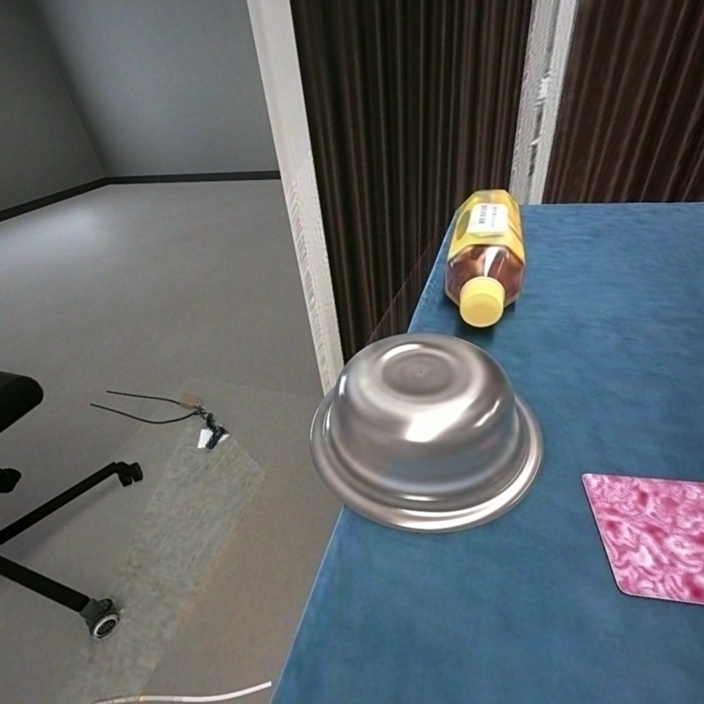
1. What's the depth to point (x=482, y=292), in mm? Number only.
272
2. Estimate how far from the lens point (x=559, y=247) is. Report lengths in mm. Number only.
421
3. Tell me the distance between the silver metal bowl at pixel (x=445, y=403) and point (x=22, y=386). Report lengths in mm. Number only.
878
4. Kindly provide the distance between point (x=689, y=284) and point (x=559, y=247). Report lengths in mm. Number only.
121
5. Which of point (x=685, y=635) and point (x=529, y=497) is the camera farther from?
point (x=529, y=497)
